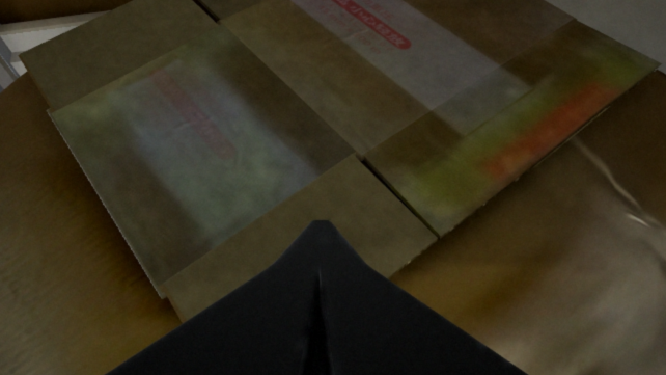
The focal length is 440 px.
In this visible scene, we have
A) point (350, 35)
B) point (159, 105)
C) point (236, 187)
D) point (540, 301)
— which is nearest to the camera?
point (540, 301)

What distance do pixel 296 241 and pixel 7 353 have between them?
5.10 inches

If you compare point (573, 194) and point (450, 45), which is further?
point (450, 45)

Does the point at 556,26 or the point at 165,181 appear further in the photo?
the point at 556,26

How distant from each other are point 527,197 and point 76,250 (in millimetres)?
172

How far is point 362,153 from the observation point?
0.173 meters

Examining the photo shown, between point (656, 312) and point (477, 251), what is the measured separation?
57 millimetres

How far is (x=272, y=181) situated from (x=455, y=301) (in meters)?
0.078

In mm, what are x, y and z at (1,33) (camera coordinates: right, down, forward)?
(-270, -125, 361)

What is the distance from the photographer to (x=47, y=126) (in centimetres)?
21.4

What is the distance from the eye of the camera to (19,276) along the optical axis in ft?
0.533

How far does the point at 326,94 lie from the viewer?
19.0cm

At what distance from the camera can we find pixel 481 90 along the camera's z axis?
193 mm

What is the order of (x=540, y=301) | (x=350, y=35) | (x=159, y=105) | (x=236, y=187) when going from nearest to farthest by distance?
1. (x=540, y=301)
2. (x=236, y=187)
3. (x=159, y=105)
4. (x=350, y=35)

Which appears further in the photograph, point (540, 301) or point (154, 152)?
point (154, 152)

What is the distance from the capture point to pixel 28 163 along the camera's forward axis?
0.656 ft

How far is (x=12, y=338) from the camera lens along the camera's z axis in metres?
0.148

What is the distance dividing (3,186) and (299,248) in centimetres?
18.4

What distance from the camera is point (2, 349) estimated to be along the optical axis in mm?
146

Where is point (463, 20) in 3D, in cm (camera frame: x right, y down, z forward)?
(6.3, -8.1, 21.9)

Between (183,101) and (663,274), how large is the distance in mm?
191

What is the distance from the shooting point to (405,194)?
0.161m

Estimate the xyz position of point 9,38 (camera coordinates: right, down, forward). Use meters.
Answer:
(-0.267, -0.122, 0.366)
